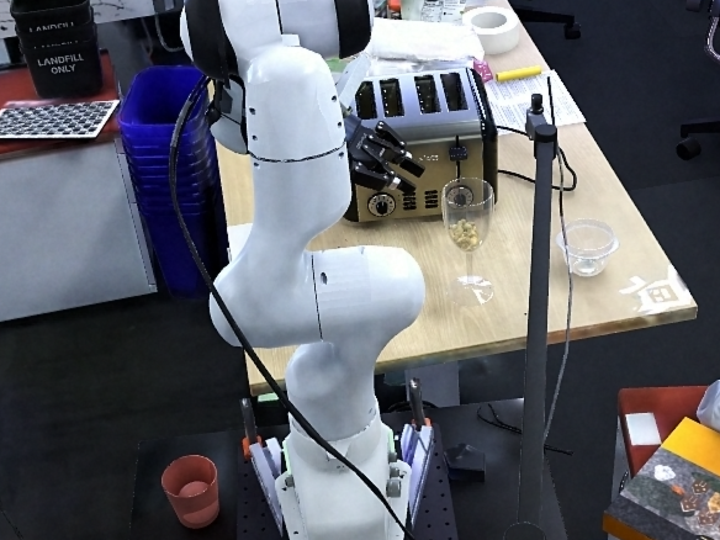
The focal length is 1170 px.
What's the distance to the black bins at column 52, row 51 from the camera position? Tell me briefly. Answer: 9.4 ft or so.
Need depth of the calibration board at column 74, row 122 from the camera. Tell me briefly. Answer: Roughly 9.3 ft from the viewpoint.
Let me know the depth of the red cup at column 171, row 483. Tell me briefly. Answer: It's 5.5 ft away.
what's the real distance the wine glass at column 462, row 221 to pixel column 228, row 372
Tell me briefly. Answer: The distance is about 4.1 ft.
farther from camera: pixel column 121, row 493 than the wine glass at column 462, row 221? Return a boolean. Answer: true
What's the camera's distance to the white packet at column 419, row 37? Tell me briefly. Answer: 8.0 ft or so.
